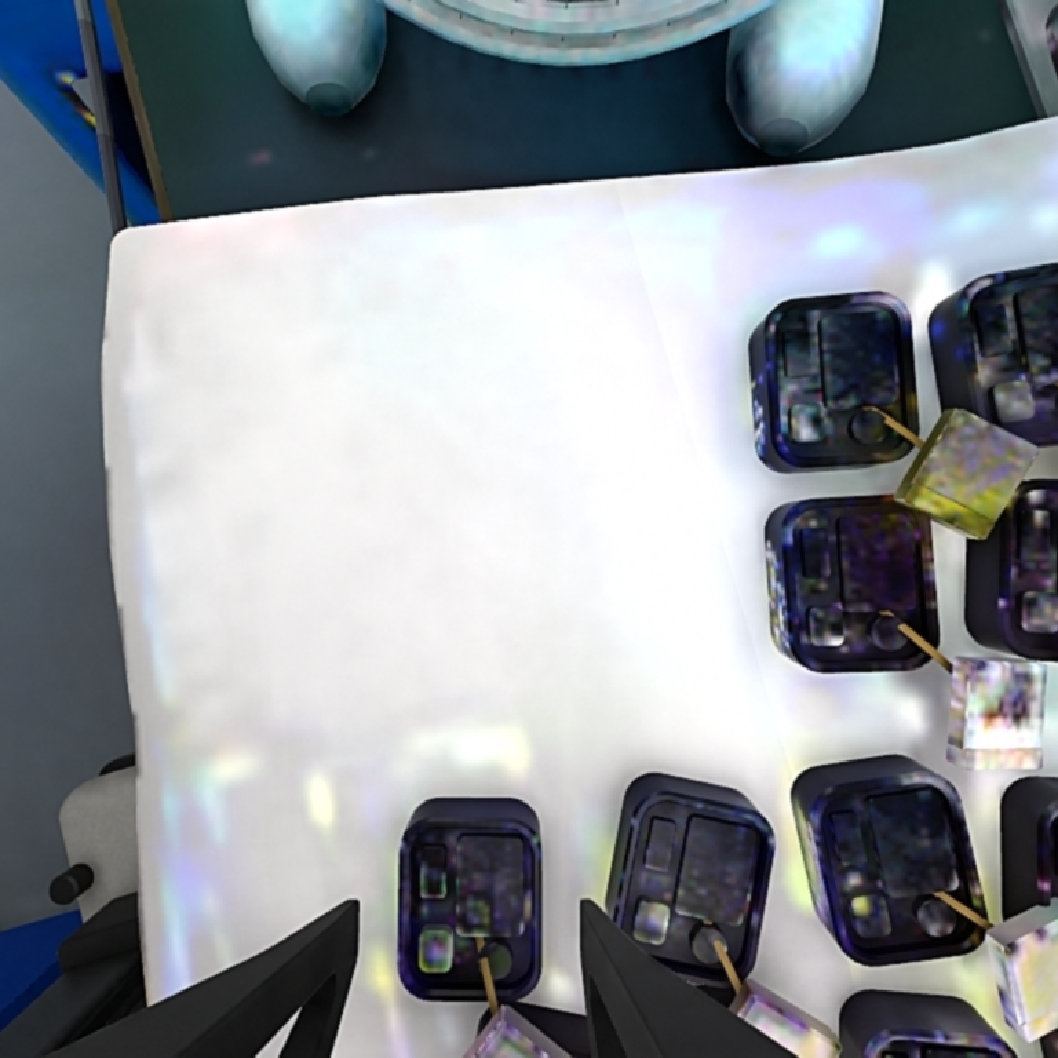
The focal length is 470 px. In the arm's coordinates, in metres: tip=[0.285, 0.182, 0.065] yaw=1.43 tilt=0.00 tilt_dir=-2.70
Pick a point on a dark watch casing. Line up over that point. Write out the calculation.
Dark watch casing: pixel (442, 916)
Where the gripper would land: (475, 885)
Error right in the image: about -0.009 m
Error up in the image: about -0.010 m
Image right, in the arm's axes = (cos(yaw), sin(yaw)) = (cos(1.43), sin(1.43)) = (0.140, 0.990)
Image up, in the arm's axes = (-sin(yaw), cos(yaw)) = (-0.990, 0.140)
Move = error right * image right + error up * image up = -0.009 * (0.140, 0.990) + (-0.010) * (-0.990, 0.140) = (0.009, -0.010) m
New position = tip + move = (0.285, 0.182) + (0.009, -0.010) = (0.294, 0.172) m
Distance to move = sqrt(0.009^2 + (-0.010)^2) = 0.013 m
Lined up to begin with (within 0.02 m)? 0.013 < 0.02, so yes
